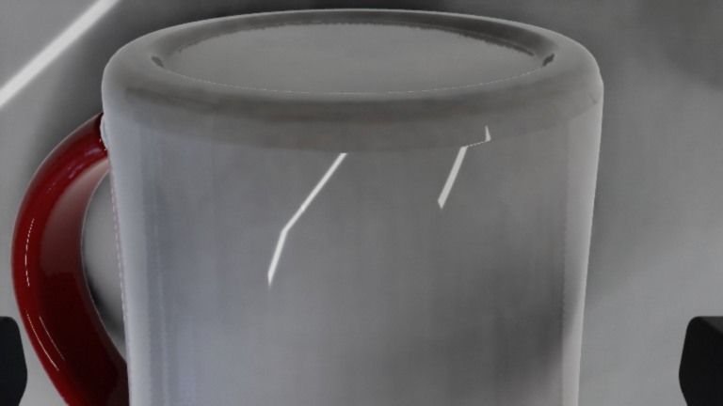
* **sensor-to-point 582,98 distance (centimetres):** 8.9
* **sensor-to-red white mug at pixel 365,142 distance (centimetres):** 7.6
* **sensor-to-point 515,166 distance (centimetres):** 8.2
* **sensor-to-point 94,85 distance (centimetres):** 14.6
